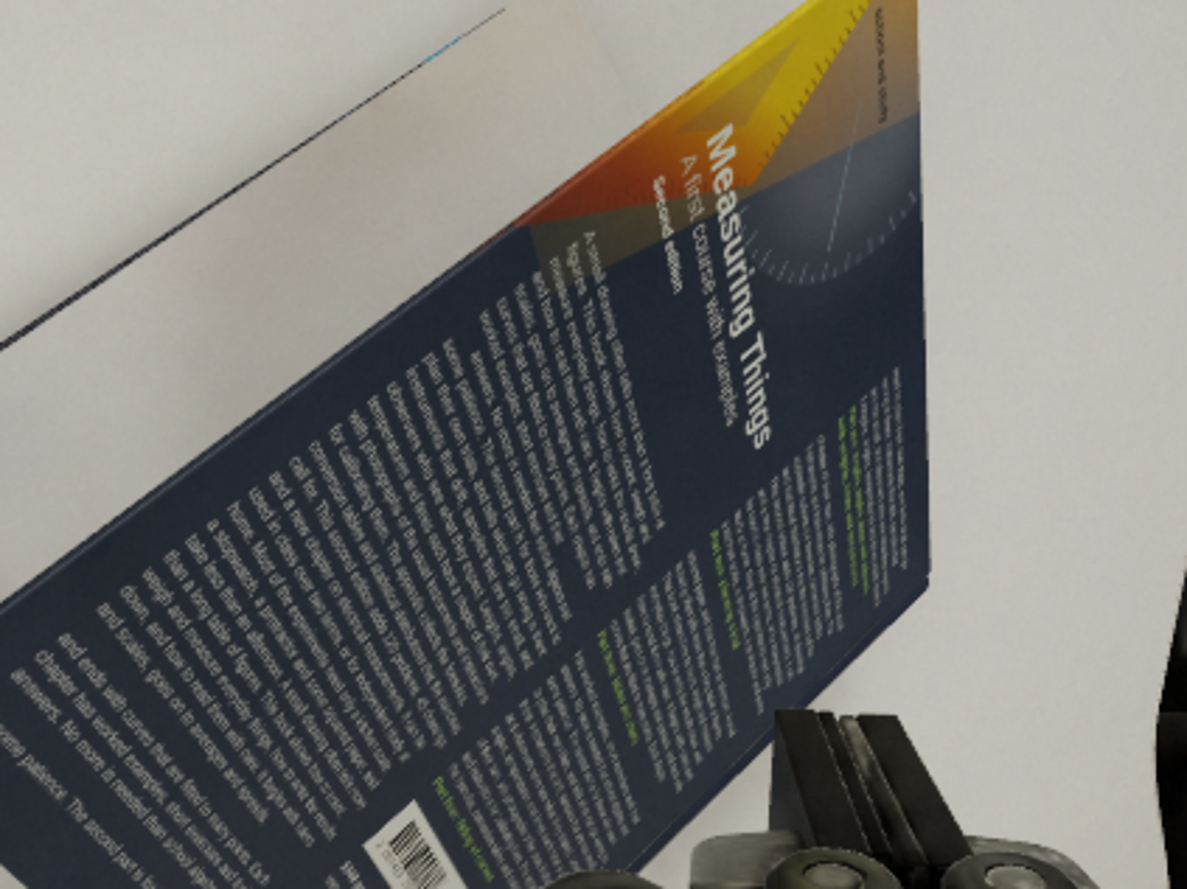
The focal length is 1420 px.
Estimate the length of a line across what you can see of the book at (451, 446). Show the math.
Real span: about 19.9 cm
Endpoints: (266, 168), (697, 816)
Span in the image = sqrt((697 - 266)^2 + (816 - 168)^2) = 778 px
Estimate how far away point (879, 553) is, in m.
0.397
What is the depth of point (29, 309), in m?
0.350
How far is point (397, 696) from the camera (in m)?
0.280
